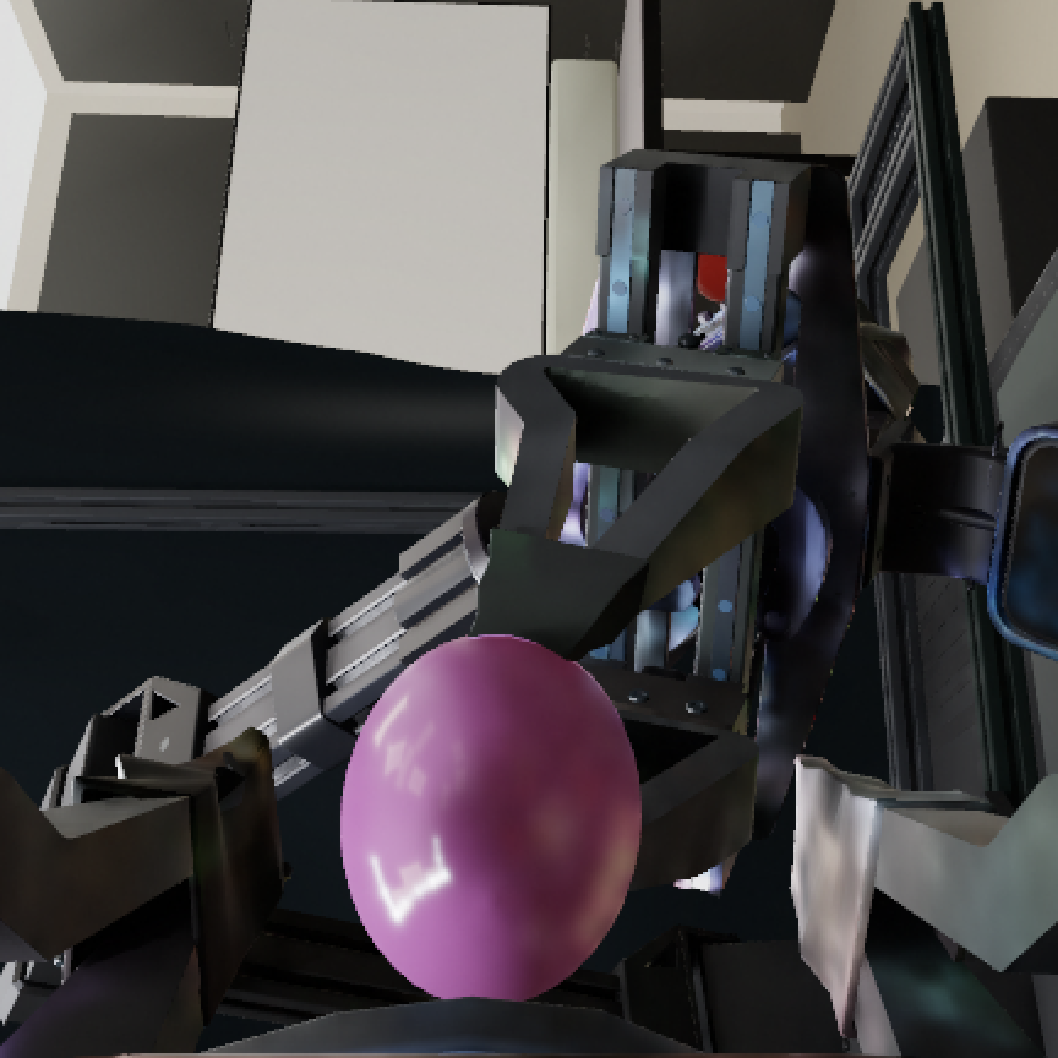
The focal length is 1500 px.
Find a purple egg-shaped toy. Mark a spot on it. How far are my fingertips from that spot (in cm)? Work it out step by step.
Where the fingertips would meet: pixel (536, 820), depth ≈ 16.9 cm
Purple egg-shaped toy: pixel (466, 826), depth ≈ 17.7 cm
Ahead = object depth - fingertip depth = 17.7 - 16.9 = 0.8 cm
Right of the fingertips ≈ -0.8 cm
Down from the fingertips ≈ 0.2 cm
Distance = sqrt(ahead^2 + right^2 + down^2) = sqrt(0.8^2 + (-0.8)^2 + 0.2^2) = 1.1 cm
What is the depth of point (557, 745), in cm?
18.6
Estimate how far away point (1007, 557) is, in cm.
30.5
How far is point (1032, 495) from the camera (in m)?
0.297
